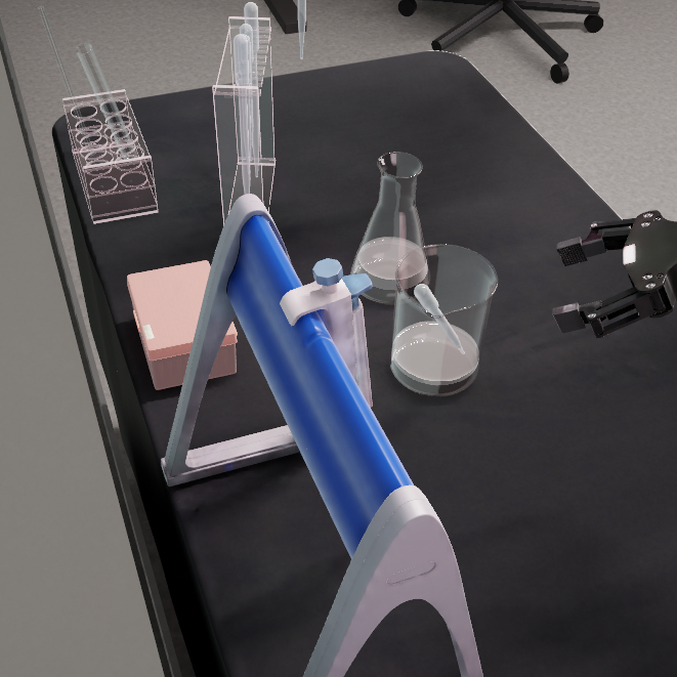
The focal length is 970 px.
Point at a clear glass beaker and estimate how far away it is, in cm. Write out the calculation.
Pixel: (431, 370)
Endpoints: (438, 396), (448, 243)
Span in pixels = sqrt((448 - 438)**2 + (396 - 243)**2) = 153 px
Actual span ~ 14.4 cm
Distance from the camera = focal length * actual span / span in pixels = 970 * 14.4 / 153 = 91.3 cm
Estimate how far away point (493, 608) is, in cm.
77.4
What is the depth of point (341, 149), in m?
1.238
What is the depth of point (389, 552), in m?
0.509
